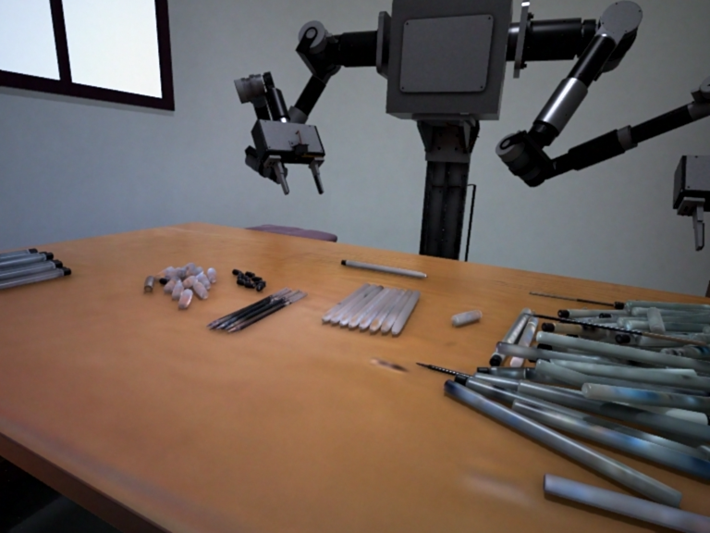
Point (456, 202) lies at a distance from the grey tube near (641, 435) of about 122 cm.
Between point (456, 202) and the grey tube near (641, 435), the object deeper in the scene is point (456, 202).
Seen from the camera, point (427, 17) lies at a depth of 104 cm.
In camera coordinates, point (519, 62) has a depth of 100 cm.
The actual distance between point (622, 443) and point (519, 62) is close to 101 cm.
Of the two, point (532, 23) and point (622, 443), the one nearest the camera is point (622, 443).
